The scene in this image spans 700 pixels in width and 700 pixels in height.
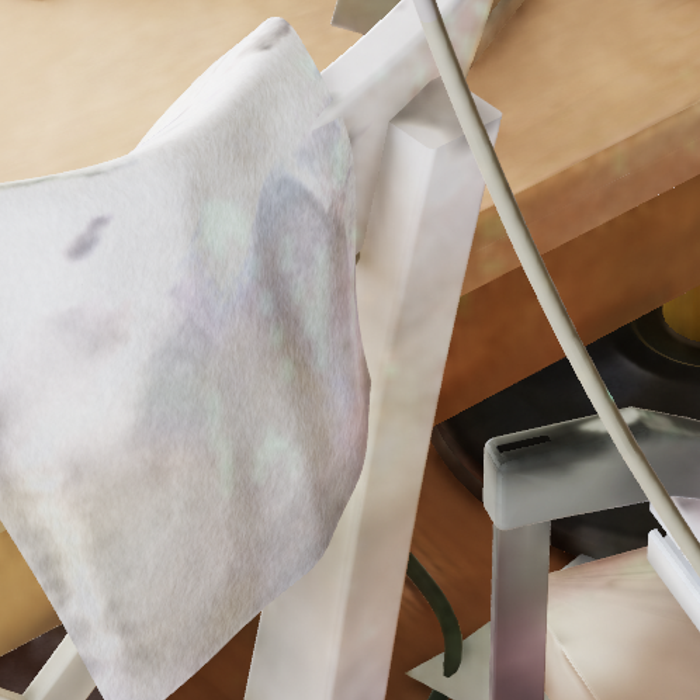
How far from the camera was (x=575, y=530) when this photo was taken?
2.673 meters

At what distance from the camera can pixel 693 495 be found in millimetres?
1504

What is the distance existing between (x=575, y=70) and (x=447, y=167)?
276 mm

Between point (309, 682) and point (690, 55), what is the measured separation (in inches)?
11.49

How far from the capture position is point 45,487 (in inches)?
54.97

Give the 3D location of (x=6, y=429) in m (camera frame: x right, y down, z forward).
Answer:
(-0.105, 0.024, 1.386)

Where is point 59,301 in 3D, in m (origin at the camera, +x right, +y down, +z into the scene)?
(-0.088, -0.015, 1.383)

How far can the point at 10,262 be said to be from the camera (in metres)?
1.375

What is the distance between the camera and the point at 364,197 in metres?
1.525

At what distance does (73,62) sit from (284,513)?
0.366m

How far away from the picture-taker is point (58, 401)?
139.3 cm

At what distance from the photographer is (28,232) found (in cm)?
137.6

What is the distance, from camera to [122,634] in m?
1.423
